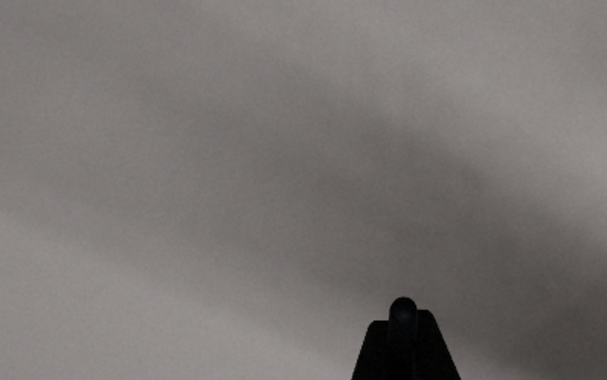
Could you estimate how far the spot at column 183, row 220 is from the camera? 0.307 m
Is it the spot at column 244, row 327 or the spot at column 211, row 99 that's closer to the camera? the spot at column 211, row 99
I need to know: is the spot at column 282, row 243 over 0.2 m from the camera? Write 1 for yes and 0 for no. 1
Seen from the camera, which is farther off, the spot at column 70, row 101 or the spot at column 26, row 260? the spot at column 26, row 260
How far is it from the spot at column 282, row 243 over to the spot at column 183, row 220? 0.044 m
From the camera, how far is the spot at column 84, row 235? 0.323 m
